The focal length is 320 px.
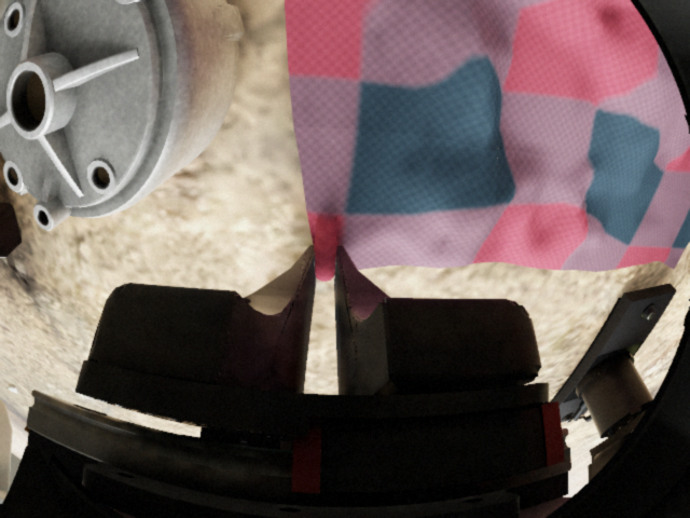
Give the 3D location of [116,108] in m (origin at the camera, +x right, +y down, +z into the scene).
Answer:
(-0.064, -0.042, 0.067)

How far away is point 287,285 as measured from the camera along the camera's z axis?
9.4cm

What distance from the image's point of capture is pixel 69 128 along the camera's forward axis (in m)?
0.068

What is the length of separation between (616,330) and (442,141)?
222 mm

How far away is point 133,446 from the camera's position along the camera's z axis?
0.030 metres

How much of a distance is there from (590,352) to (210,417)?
309 millimetres

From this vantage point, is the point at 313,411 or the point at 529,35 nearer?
the point at 313,411

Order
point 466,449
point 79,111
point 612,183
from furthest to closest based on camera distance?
point 612,183 → point 79,111 → point 466,449

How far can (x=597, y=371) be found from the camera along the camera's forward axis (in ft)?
0.707

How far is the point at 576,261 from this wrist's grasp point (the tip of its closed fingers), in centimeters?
15.0

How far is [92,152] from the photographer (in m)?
0.073

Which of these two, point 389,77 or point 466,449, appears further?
point 389,77

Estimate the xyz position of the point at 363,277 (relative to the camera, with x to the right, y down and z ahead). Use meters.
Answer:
(0.006, 0.006, 0.103)

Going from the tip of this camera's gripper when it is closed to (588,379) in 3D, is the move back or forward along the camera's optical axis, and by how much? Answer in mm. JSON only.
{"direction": "forward", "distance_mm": 78}

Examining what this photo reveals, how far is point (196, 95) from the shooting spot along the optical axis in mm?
78

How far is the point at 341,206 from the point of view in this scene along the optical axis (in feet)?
0.445

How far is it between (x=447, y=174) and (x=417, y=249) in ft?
0.132

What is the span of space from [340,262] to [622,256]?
193 mm

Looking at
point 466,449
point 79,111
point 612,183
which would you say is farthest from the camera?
point 612,183

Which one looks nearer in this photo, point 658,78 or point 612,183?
point 658,78

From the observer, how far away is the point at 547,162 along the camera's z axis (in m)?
0.123

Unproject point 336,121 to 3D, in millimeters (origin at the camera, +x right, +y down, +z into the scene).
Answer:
(-3, -52, 114)

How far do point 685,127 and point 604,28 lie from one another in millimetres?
87

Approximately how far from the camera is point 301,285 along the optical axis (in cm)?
9.6

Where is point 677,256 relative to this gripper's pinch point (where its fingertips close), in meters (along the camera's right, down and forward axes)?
(0.281, 0.005, 0.017)

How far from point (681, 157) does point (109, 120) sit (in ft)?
0.907

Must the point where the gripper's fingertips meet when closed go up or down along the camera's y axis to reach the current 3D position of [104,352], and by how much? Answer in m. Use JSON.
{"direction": "down", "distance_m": 0.019}
